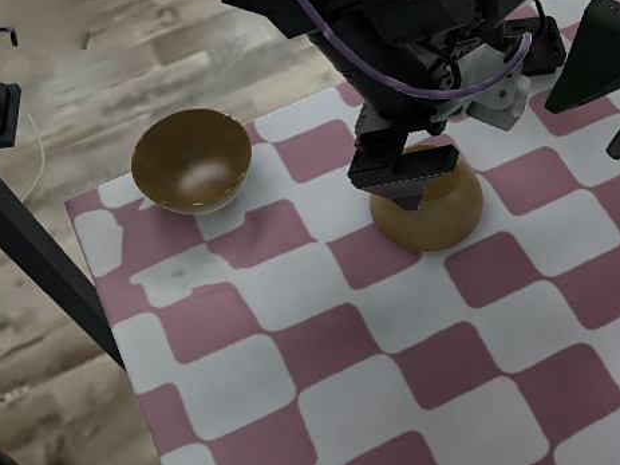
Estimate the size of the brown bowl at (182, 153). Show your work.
Real span ≈ 12.1 cm
Edge pixels: (131, 161), (251, 161)
Span in pixels = 251 − 131 = 120 px
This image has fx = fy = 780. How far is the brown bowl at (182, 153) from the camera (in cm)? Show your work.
Depth = focal length × real span ÷ span in pixels = 780 × 12.1 ÷ 120 = 78.7 cm
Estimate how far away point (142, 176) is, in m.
0.781
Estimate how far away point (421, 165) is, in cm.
62.8
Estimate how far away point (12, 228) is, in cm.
101.1
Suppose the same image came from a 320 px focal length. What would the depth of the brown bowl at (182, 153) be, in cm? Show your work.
Depth = focal length × real span ÷ span in pixels = 320 × 12.1 ÷ 120 = 32.3 cm
